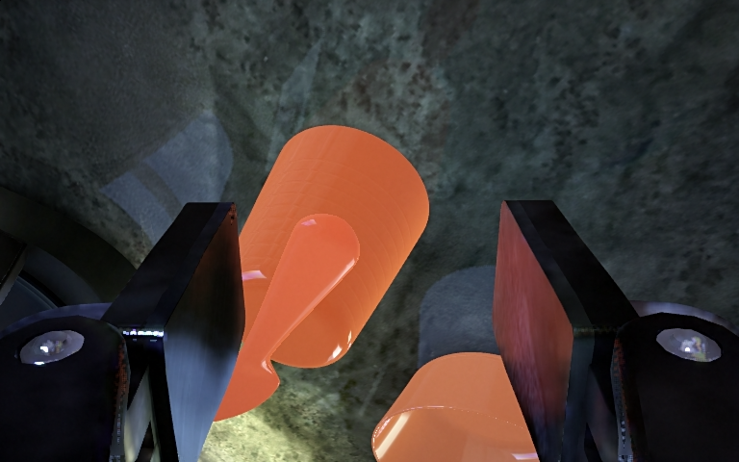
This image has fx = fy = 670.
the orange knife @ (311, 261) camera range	21.4 cm.
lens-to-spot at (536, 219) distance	9.0 cm.
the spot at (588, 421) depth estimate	6.6 cm.
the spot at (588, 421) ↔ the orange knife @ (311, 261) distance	15.4 cm.
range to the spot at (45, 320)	6.1 cm.
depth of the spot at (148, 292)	7.2 cm.
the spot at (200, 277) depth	7.9 cm.
